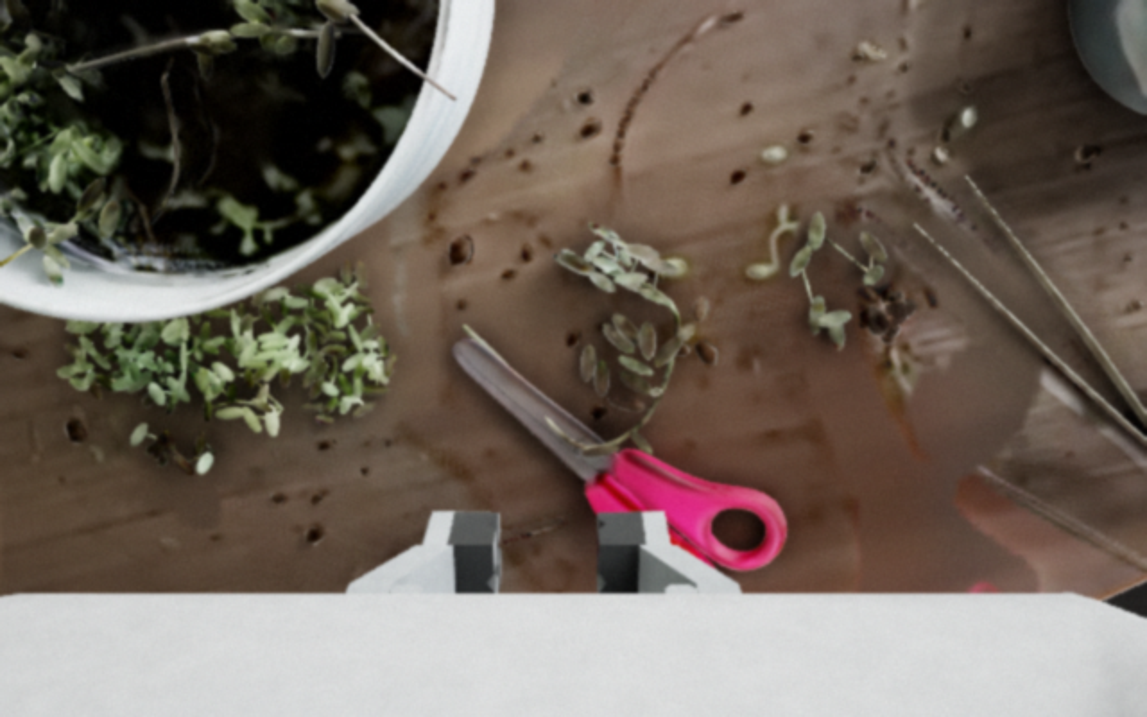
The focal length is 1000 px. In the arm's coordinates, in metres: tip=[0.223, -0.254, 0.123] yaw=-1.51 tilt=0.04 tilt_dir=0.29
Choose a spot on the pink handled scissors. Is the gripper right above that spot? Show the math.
Pink handled scissors: pixel (637, 475)
Where the gripper would land: (560, 369)
Error right in the image ~ 0.026 m
Error up in the image ~ -0.036 m
Image right, in the arm's axes = (cos(yaw), sin(yaw)) = (cos(-1.51), sin(-1.51)) = (0.061, -0.998)
Image up, in the arm's axes = (-sin(yaw), cos(yaw)) = (0.998, 0.061)
Move = error right * image right + error up * image up = 0.026 * (0.061, -0.998) + (-0.036) * (0.998, 0.061) = (-0.034, -0.028) m
New position = tip + move = (0.223, -0.254) + (-0.034, -0.028) = (0.189, -0.282) m
Distance to move = sqrt((-0.034)**2 + (-0.028)**2) = 0.044 m
Lined up (within 0.02 m)? 0.044 >= 0.02, so no
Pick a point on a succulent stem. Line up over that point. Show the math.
Succulent stem: pixel (653, 264)
Where the gripper would land: (560, 369)
Error right in the image ~ 0.030 m
Error up in the image ~ 0.040 m
Image right, in the arm's axes = (cos(yaw), sin(yaw)) = (cos(-1.51), sin(-1.51)) = (0.061, -0.998)
Image up, in the arm's axes = (-sin(yaw), cos(yaw)) = (0.998, 0.061)
Move = error right * image right + error up * image up = 0.030 * (0.061, -0.998) + 0.040 * (0.998, 0.061) = (0.042, -0.027) m
New position = tip + move = (0.223, -0.254) + (0.042, -0.027) = (0.265, -0.281) m
Distance to move = sqrt(0.042**2 + (-0.027)**2) = 0.050 m
Already lined up (within 0.02 m)? 0.050 >= 0.02, so no
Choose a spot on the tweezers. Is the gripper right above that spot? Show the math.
Tweezers: pixel (1038, 275)
Where the gripper would land: (560, 369)
Error right in the image ~ 0.154 m
Error up in the image ~ 0.035 m
Image right, in the arm's axes = (cos(yaw), sin(yaw)) = (cos(-1.51), sin(-1.51)) = (0.061, -0.998)
Image up, in the arm's axes = (-sin(yaw), cos(yaw)) = (0.998, 0.061)
Move = error right * image right + error up * image up = 0.154 * (0.061, -0.998) + 0.035 * (0.998, 0.061) = (0.044, -0.152) m
New position = tip + move = (0.223, -0.254) + (0.044, -0.152) = (0.267, -0.406) m
Distance to move = sqrt(0.044**2 + (-0.152)**2) = 0.158 m
Lined up (within 0.02 m)? 0.158 >= 0.02, so no
